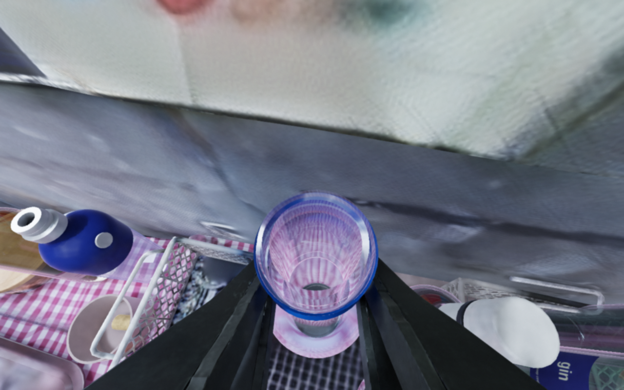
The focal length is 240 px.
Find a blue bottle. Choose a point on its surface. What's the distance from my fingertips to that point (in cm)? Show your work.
Where the fingertips would meet: pixel (316, 261), depth ≈ 9.7 cm
Blue bottle: pixel (108, 238), depth ≈ 31.3 cm
Forward = object depth - fingertip depth = 31.3 - 9.7 = 21.6 cm
Right of the fingertips ≈ -26.4 cm
Down from the fingertips ≈ 3.0 cm
Distance = √(forward² + right² + down²) = √(21.6² + (-26.4)² + 3.0²) = 34.2 cm
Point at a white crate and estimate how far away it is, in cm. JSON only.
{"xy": [485, 285], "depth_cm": 33.3}
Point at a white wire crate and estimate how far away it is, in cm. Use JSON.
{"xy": [206, 265], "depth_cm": 41.8}
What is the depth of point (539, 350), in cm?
12.0
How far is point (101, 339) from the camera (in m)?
0.409
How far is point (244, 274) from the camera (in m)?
0.073
